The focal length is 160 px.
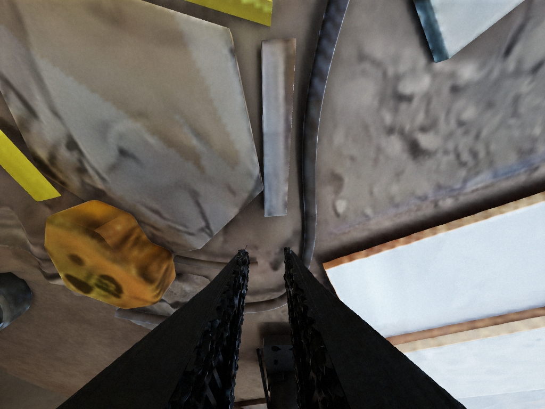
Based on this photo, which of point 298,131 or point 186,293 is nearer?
point 298,131

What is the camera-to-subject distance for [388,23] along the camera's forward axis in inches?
3.32

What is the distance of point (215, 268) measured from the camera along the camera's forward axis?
0.146m

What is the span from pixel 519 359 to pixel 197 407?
33.2cm

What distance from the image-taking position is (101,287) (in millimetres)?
125

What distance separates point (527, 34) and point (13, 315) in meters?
0.500

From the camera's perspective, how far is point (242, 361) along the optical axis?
26.4cm

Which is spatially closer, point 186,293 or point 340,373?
point 340,373

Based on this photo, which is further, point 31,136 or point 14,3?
point 31,136

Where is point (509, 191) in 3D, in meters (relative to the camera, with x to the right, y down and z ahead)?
(0.184, -0.010, 0.123)

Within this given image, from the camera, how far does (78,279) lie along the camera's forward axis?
12.2 cm

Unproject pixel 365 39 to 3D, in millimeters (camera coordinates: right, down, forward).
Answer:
(52, -91, 87)

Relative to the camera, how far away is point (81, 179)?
118 millimetres

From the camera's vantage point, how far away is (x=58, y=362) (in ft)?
0.922

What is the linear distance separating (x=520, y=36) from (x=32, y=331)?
1.913ft

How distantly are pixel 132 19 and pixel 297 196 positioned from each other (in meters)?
0.135

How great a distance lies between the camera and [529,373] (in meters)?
0.181
